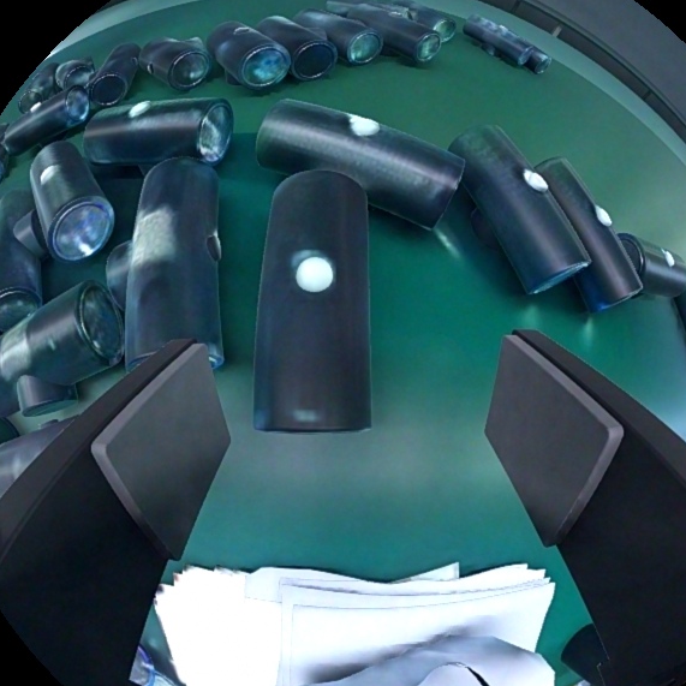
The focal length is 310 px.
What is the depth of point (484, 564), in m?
0.15
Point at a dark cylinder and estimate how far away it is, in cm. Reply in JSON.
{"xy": [320, 285], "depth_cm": 10.3}
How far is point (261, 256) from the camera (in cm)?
16.1
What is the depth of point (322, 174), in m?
0.11
